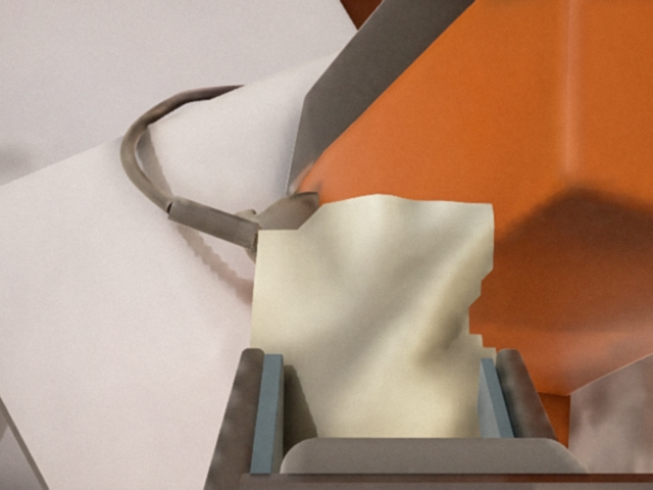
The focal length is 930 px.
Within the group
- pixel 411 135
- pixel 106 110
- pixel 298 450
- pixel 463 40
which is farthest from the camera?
pixel 106 110

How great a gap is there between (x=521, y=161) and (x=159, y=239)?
21.3 cm

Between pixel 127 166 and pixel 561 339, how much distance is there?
185mm

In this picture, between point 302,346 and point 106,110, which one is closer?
point 302,346

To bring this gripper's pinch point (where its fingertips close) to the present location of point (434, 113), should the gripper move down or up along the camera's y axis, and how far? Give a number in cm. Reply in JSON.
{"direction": "up", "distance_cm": 6.8}

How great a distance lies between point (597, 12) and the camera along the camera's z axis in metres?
0.228

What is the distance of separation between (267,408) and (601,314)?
0.163 metres

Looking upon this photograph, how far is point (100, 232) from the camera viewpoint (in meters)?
0.399

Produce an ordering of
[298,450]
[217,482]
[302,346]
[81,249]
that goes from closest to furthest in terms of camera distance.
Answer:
[298,450]
[217,482]
[302,346]
[81,249]

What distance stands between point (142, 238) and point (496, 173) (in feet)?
0.669

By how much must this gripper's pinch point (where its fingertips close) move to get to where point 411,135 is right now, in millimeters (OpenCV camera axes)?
(19, -63, 140)

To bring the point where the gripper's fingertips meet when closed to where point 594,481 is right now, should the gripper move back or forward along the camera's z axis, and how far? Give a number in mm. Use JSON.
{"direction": "back", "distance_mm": 103}

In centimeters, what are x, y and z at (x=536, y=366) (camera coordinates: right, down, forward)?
(7.5, 4.3, 32.9)

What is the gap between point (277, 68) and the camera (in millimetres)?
692

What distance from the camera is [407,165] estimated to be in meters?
0.300

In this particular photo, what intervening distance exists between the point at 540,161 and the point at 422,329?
8.2 cm

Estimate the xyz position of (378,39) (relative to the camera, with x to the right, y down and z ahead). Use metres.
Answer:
(0.020, -0.080, 0.359)

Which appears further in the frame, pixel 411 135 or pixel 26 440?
pixel 26 440

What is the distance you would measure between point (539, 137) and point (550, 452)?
0.168m

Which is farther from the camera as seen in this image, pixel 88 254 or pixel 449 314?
pixel 88 254

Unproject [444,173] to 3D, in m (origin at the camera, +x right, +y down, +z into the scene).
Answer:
(0.035, -0.021, 0.274)

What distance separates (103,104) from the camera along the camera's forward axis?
0.637 m

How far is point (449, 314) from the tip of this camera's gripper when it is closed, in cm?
2.2

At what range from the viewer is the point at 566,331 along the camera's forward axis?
291 millimetres

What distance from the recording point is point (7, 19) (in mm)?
633

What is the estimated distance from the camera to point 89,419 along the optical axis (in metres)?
0.375

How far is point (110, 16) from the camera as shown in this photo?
2.163 feet
